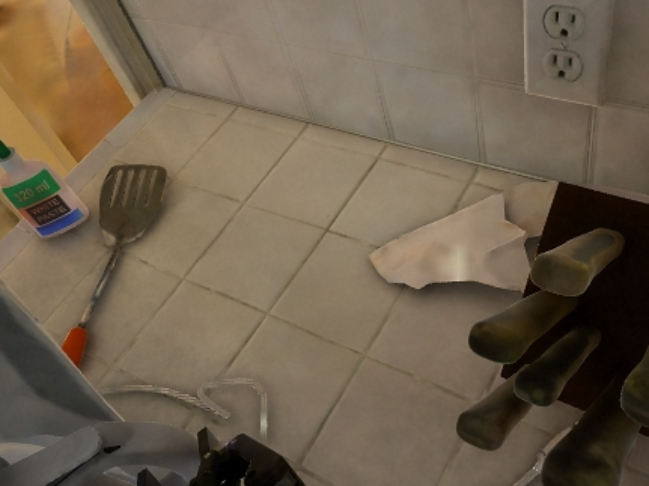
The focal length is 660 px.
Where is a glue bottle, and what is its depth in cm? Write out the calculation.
Location: (42, 211)
Opposite edges: (7, 200), (49, 164)
Size in the image = √((49 − 7)² + (200 − 164)²) = 55 px
Actual size ≈ 5.9 cm
Distance = focal length × actual size / size in the image = 660 × 5.9 / 55 = 70.8 cm
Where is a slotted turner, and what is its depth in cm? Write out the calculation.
Location: (140, 217)
Opposite edges: (99, 205), (160, 205)
Size in the image = 160 − 99 = 61 px
Actual size ≈ 6.9 cm
Distance = focal length × actual size / size in the image = 660 × 6.9 / 61 = 74.7 cm
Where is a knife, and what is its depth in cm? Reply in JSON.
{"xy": [548, 270], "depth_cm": 25.4}
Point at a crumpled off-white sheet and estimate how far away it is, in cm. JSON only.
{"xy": [444, 250], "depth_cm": 61.1}
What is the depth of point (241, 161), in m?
0.779
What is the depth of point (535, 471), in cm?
48.9
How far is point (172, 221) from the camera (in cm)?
74.2
